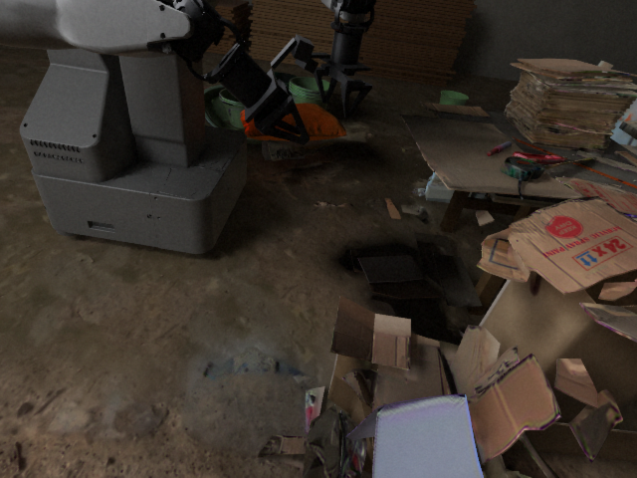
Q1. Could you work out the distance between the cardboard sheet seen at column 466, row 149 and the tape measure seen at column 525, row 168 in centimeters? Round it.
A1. Approx. 16cm.

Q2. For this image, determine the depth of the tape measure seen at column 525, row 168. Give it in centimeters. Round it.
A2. Approx. 82cm.

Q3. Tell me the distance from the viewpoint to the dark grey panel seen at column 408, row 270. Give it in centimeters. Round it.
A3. Approx. 120cm.

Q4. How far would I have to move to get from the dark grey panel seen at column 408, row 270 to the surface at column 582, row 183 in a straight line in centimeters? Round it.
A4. Approx. 51cm.

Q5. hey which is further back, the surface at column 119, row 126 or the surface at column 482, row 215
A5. The surface at column 119, row 126.

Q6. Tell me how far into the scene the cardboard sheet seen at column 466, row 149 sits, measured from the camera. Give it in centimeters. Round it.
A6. Approx. 95cm.

